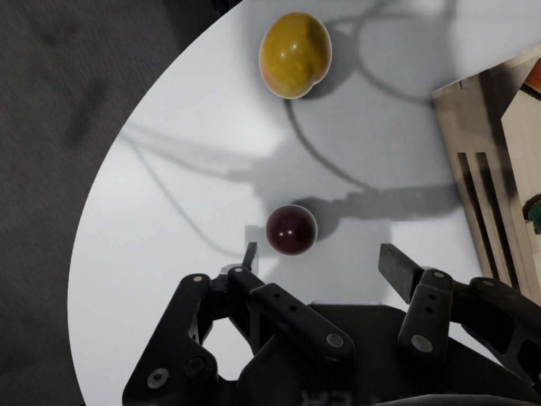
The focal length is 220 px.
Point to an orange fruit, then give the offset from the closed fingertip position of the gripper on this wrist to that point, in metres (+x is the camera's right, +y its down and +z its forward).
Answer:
(298, 64), offset (-0.013, -0.139, -0.002)

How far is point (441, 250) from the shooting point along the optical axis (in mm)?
250

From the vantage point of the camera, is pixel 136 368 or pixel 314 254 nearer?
pixel 136 368

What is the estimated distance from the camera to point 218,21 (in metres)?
0.206

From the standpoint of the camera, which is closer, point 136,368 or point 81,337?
point 136,368

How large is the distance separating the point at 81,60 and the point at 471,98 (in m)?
1.293

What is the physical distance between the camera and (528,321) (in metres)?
0.080

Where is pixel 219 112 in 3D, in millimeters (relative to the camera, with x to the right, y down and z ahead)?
(-52, -93, 224)

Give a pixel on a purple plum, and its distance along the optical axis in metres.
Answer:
(298, 238), 0.197 metres

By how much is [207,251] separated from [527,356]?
0.805ft

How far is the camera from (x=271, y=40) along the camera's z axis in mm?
165

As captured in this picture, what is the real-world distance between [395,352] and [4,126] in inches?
61.70

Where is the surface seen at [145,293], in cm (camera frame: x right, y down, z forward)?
(-15.6, 11.3, 27.2)

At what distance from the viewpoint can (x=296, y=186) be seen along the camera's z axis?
23.8cm

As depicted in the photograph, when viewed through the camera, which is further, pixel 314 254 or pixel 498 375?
pixel 314 254

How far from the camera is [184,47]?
878mm

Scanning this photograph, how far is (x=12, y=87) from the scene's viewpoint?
36.66 inches

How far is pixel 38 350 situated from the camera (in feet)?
4.074

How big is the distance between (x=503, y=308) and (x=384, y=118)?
185 millimetres
